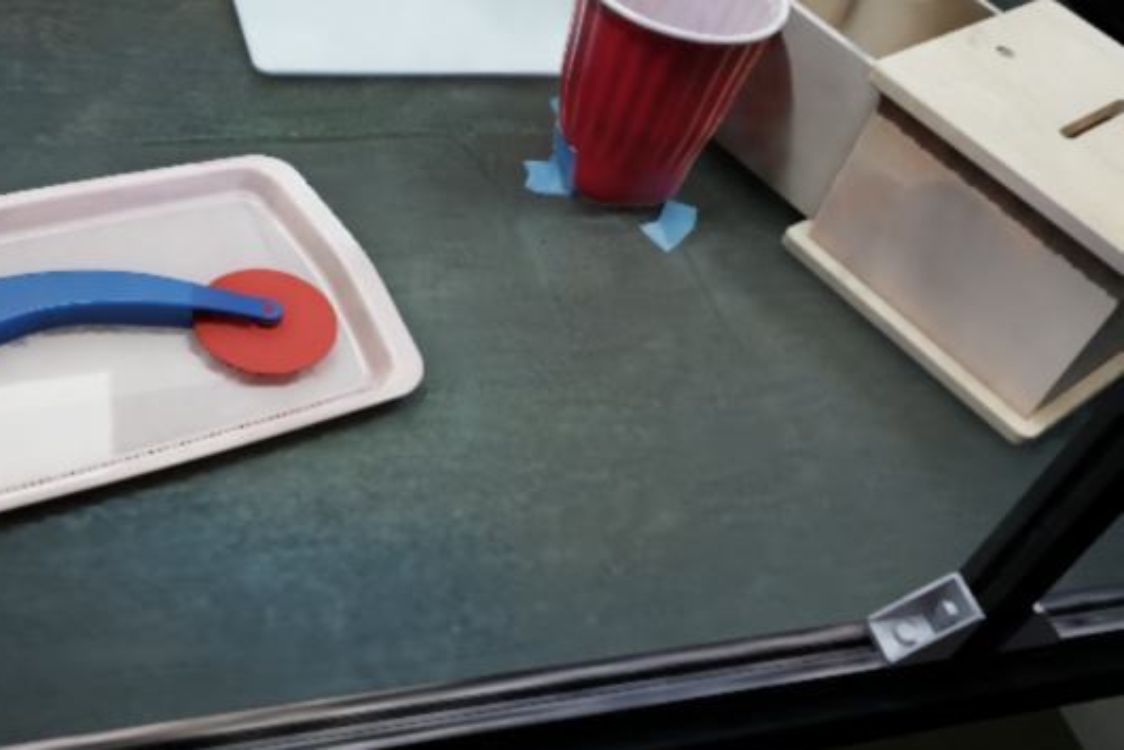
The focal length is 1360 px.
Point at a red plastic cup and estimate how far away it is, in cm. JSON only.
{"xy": [633, 138], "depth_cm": 62.4}
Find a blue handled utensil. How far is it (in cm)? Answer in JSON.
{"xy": [284, 329], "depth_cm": 54.9}
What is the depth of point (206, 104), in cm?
65.3
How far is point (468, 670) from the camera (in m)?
0.471
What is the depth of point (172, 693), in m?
0.441
